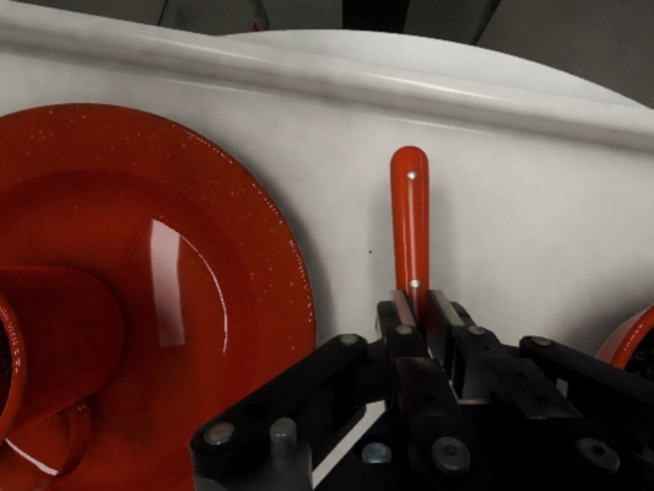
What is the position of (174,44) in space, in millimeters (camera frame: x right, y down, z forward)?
(-83, -111, 213)

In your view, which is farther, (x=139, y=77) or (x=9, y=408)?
(x=139, y=77)

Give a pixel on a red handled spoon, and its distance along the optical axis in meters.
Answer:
(417, 244), 0.166 meters

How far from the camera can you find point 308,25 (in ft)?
3.263

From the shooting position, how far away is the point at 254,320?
0.699 ft

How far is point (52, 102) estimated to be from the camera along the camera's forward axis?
241 mm

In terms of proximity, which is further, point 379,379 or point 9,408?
point 9,408

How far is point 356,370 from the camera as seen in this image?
112 millimetres

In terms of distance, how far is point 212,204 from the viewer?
0.214m

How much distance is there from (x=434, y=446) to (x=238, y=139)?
8.22 inches

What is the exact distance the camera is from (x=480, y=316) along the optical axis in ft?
0.723

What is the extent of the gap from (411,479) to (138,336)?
0.200 m

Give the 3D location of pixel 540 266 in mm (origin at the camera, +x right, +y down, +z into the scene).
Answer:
(129, 13, 220)

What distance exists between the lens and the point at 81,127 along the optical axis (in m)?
0.216

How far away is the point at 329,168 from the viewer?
0.754 ft

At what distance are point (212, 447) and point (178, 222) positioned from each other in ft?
0.575

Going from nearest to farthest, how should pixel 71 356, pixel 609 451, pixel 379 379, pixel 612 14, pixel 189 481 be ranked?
pixel 609 451 < pixel 379 379 < pixel 71 356 < pixel 189 481 < pixel 612 14

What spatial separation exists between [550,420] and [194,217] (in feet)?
0.660

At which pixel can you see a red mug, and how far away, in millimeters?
[33, 303], 170 millimeters
